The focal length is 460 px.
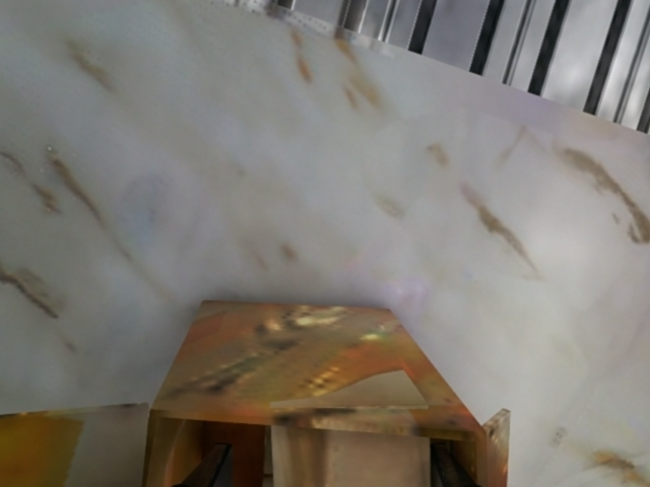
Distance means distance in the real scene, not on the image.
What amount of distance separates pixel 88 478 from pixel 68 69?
0.685ft

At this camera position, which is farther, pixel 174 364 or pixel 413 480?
pixel 174 364

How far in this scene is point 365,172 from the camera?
27.9 cm

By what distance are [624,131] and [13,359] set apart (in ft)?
1.30

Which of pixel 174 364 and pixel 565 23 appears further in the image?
pixel 565 23

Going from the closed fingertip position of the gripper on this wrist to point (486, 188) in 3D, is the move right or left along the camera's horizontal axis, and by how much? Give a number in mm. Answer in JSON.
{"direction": "right", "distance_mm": 99}

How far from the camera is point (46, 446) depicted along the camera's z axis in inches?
5.46

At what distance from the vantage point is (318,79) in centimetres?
26.9

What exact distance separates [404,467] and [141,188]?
0.656ft

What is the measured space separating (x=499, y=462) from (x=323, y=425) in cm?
6.5

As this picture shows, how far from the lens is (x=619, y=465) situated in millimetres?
322

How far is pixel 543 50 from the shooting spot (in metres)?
0.29

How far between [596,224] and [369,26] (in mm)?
193

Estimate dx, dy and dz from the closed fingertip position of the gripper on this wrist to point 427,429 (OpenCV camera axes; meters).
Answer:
(0.031, -0.024, -0.038)

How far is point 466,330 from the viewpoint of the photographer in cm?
29.8

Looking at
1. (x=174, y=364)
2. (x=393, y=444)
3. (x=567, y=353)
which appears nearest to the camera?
(x=393, y=444)

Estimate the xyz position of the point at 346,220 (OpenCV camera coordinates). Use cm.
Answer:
(1.3, -1.4, 28.1)

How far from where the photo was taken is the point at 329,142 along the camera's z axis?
274mm

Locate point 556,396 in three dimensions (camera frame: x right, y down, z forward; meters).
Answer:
(0.158, 0.104, 0.310)

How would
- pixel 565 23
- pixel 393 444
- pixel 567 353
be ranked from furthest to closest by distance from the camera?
pixel 567 353, pixel 565 23, pixel 393 444

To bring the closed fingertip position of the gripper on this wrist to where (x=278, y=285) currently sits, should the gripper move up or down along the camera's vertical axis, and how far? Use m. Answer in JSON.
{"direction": "up", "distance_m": 0.061}

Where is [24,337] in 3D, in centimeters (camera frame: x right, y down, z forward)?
(-16.9, 5.3, 27.1)

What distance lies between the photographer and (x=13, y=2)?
9.83 inches

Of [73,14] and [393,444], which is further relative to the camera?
[73,14]

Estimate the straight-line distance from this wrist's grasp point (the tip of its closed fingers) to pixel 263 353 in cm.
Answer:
5.0

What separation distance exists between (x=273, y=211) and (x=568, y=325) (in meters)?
0.21

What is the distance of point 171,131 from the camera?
265mm
